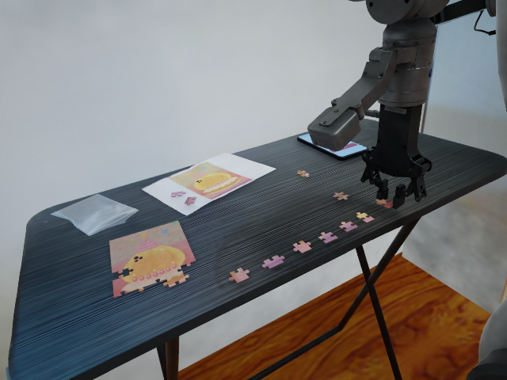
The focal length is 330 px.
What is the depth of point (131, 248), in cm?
46.4
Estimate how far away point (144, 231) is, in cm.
49.8
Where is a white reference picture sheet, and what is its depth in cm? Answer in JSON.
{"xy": [221, 176], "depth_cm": 64.4}
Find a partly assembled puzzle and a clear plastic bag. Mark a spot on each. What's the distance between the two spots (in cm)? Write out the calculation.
Partly assembled puzzle: at (166, 240), depth ≈ 47.3 cm
Clear plastic bag: at (85, 216), depth ≈ 54.6 cm
Offset in the image plane ≈ 15.6 cm
Depth offset = 54.6 - 47.3 = 7.3 cm
Straight-line distance = √(offset in the image plane² + depth offset²) = √(15.6² + 7.3²) = 17.2 cm
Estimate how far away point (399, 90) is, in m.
0.387
